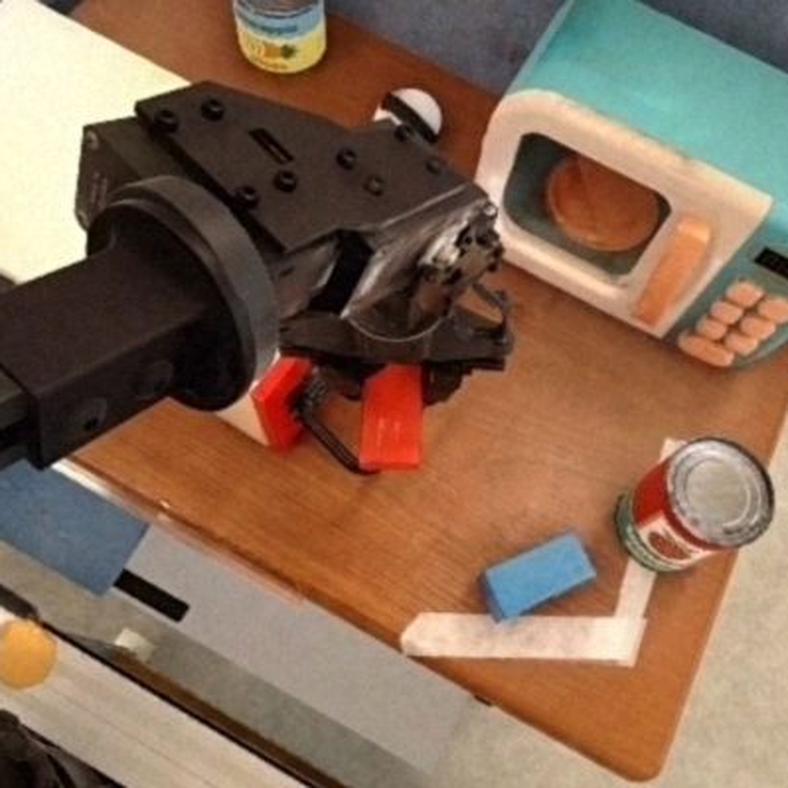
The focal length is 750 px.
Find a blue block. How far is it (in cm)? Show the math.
Pixel: (569, 561)
Opposite edges: (486, 599), (586, 551)
Apparent size = sqrt((586 - 486)^2 + (599 - 551)^2) = 111 px
Real size: about 6.3 cm
Distance = focal length * real size / apparent size = 750 * 6.3 / 111 = 42.6 cm
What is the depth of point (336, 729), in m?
0.992
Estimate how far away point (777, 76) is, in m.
0.420
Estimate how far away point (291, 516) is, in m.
0.437
